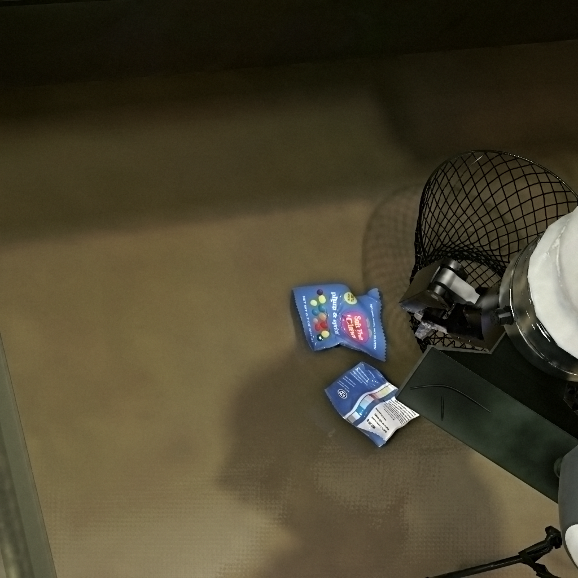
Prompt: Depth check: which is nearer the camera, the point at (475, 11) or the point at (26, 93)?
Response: the point at (26, 93)

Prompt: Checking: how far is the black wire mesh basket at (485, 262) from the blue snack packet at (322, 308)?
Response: 0.182 m

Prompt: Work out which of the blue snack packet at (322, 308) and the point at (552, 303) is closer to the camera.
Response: the point at (552, 303)

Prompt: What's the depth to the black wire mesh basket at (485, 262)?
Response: 0.960 m

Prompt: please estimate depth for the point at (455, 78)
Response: 1.067 m

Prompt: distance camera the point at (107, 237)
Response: 0.864 m

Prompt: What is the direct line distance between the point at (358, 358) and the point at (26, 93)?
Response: 0.375 m

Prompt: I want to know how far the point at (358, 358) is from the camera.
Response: 0.875 m

